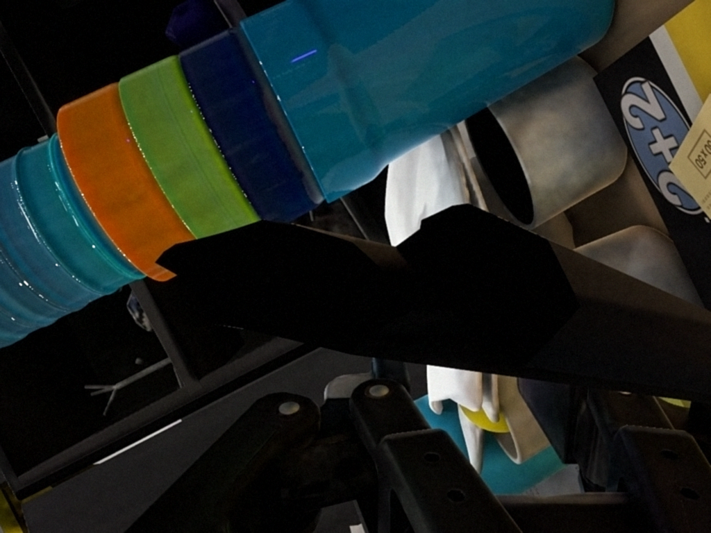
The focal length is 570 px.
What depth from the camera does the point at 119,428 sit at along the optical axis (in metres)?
1.039

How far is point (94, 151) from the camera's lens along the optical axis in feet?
0.722

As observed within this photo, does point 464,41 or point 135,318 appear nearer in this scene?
point 464,41

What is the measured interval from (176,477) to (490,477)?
2.608 ft

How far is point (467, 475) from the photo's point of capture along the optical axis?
0.086m

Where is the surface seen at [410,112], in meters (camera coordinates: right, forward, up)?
(0.023, 0.237, 0.064)

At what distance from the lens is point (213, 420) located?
101.9 centimetres

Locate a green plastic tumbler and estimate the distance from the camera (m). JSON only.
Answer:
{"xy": [172, 116], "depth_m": 0.220}

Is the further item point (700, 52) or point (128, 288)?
point (128, 288)

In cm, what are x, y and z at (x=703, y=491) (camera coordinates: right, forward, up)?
(5.0, 8.2, -3.2)

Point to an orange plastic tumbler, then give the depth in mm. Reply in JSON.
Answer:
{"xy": [91, 152], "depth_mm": 220}

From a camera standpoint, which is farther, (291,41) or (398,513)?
(291,41)

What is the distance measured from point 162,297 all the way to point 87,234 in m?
0.875

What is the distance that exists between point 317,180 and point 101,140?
3.35 inches

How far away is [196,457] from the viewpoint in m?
1.010

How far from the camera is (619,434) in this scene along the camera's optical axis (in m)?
0.098

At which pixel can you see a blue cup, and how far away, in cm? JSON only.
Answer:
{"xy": [31, 263], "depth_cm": 23.0}

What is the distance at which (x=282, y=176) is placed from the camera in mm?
232

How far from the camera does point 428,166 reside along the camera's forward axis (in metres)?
0.308

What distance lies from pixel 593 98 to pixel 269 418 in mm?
239
